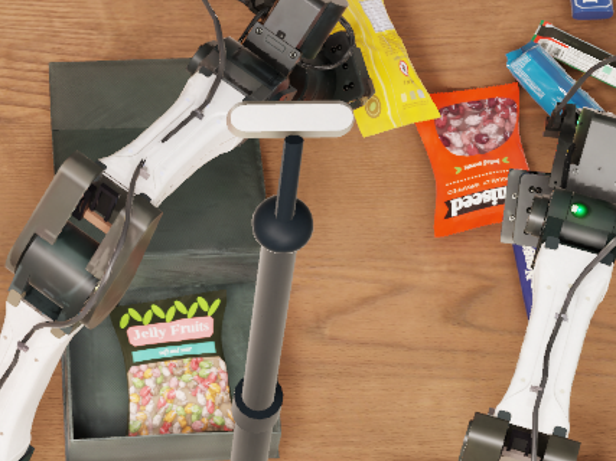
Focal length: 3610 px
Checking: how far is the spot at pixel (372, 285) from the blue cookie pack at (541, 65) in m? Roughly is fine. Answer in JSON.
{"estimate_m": 0.3}

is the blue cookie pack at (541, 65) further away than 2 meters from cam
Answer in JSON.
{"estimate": true}

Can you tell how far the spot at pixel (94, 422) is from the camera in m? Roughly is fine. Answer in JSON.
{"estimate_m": 3.4}

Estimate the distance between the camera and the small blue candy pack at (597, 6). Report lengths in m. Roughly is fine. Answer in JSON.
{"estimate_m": 3.6}

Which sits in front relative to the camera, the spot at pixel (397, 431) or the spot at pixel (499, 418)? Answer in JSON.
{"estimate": "spot at pixel (499, 418)"}

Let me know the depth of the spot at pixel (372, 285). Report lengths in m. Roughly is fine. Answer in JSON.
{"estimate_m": 3.5}

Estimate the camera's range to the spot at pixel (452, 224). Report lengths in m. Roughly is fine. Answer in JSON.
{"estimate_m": 3.5}

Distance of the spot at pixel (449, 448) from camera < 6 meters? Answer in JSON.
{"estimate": true}

